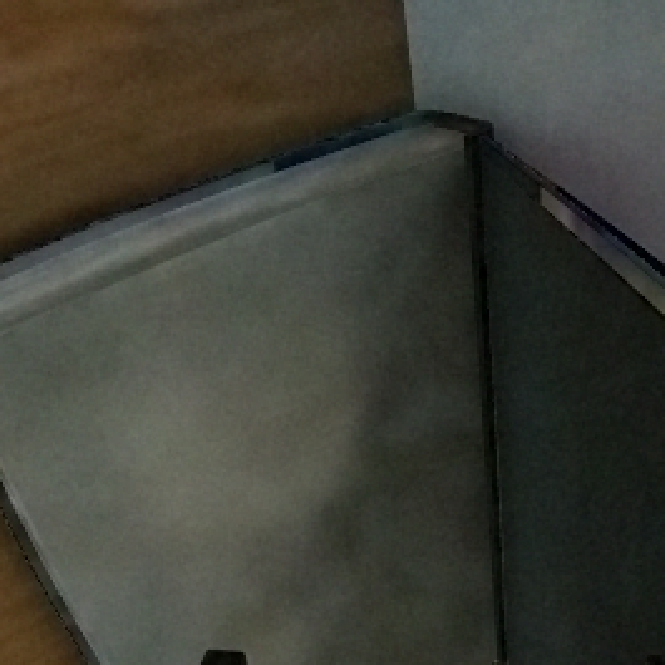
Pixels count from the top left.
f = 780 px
### Depth reading at point column 606, row 490?
The camera is 159 mm from point column 606, row 490.

### I'd like the distance from the camera to the book near column 232, row 362.
It's roughly 185 mm from the lens.

### Taking depth into account, what's the distance between the book near column 232, row 362 and point column 523, row 626?
Somewhere around 162 mm.

### If I'm looking through this camera, how far away is point column 523, row 626?
The depth is 270 mm.

### Find out if point column 603, row 638 is farther than 420 mm from the camera
no

### Is point column 114, row 390 less than 360 mm out from the lens?
yes

### Estimate depth: point column 18, row 196.
I'd say 175 mm.

